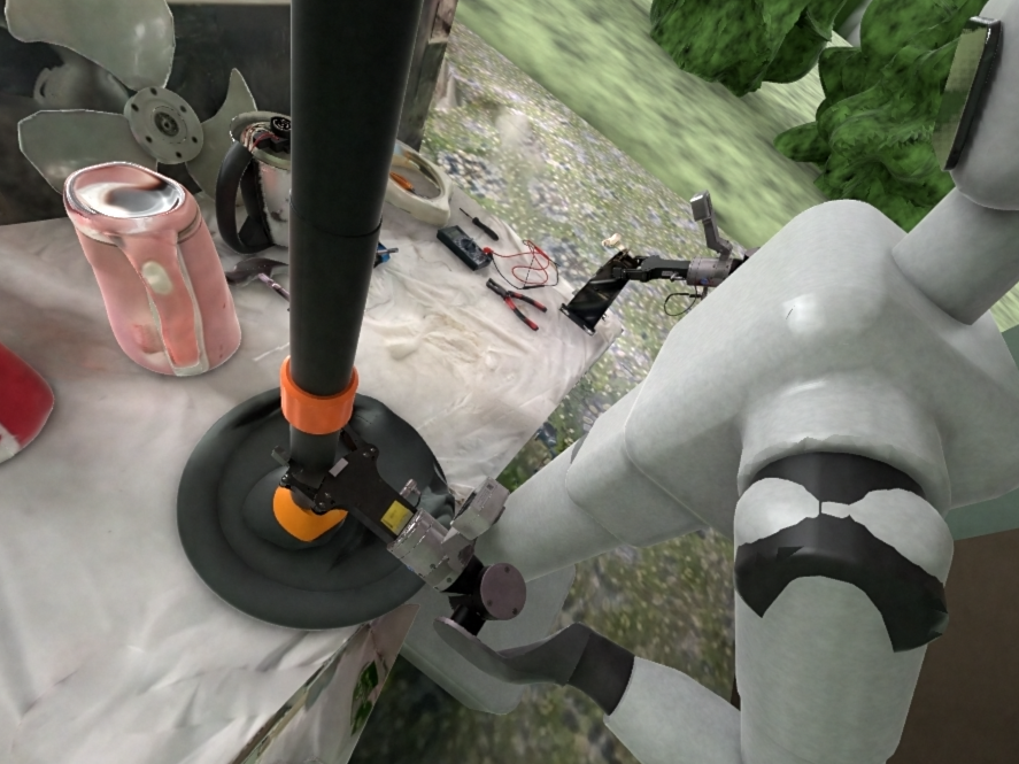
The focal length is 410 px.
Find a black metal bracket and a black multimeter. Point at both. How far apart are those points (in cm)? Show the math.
Black metal bracket: at (600, 293), depth ~ 97.2 cm
Black multimeter: at (471, 260), depth ~ 102.3 cm
Difference across the image ~ 31.8 cm
Depth difference = 102.3 - 97.2 = 5.1 cm
Total distance = sqrt(difference across the image**2 + depth difference**2) = sqrt(31.8**2 + 5.1**2) = 32.2 cm
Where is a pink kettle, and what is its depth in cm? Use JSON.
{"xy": [149, 306], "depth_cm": 54.2}
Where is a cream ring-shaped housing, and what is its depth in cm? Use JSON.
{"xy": [401, 155], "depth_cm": 104.6}
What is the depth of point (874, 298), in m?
0.25
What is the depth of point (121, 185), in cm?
49.6
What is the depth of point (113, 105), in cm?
81.5
